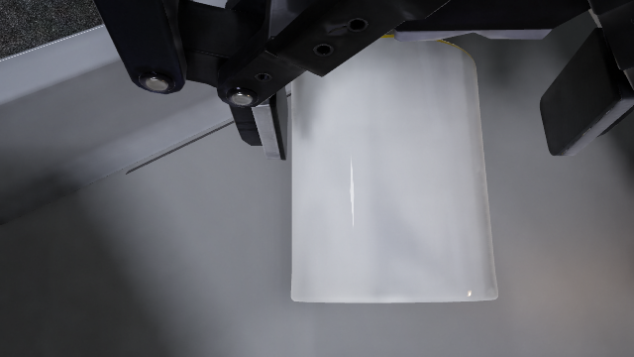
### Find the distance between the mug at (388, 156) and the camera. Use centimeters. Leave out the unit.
16.4

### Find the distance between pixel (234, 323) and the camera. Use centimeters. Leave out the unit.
20.8

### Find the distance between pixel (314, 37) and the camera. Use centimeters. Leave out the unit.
8.3

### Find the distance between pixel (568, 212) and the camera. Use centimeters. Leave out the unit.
28.8

